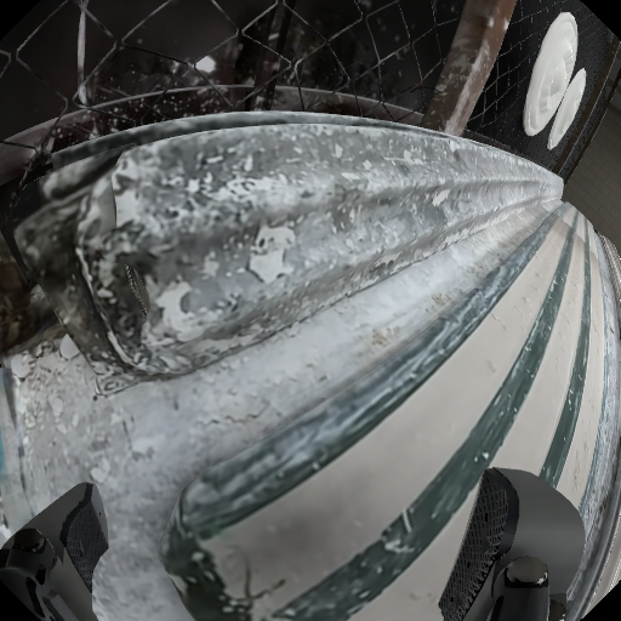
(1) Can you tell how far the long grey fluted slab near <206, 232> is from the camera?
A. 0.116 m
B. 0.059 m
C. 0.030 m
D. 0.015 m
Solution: A.
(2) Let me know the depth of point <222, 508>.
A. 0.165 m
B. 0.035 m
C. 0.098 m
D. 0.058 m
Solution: C.
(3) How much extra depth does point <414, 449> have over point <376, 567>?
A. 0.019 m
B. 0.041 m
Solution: B.
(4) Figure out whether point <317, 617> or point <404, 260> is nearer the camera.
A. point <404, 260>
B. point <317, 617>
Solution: B.
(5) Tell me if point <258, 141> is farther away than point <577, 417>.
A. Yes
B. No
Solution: B.
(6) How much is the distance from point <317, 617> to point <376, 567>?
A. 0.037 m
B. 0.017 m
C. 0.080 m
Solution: A.
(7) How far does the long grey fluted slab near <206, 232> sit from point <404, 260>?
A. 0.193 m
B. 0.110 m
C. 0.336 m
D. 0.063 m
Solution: A.
